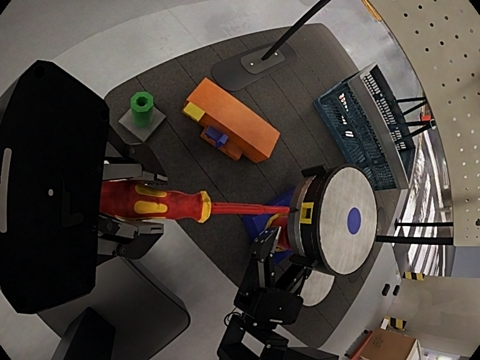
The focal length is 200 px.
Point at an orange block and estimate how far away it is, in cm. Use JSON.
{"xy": [206, 102], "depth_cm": 28.2}
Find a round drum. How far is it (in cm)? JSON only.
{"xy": [309, 257], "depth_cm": 21.7}
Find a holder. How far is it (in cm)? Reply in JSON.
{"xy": [147, 115], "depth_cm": 23.8}
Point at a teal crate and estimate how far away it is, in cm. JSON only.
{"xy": [369, 160], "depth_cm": 42.3}
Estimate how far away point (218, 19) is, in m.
1.19
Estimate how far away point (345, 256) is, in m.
0.22
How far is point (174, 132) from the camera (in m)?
0.30
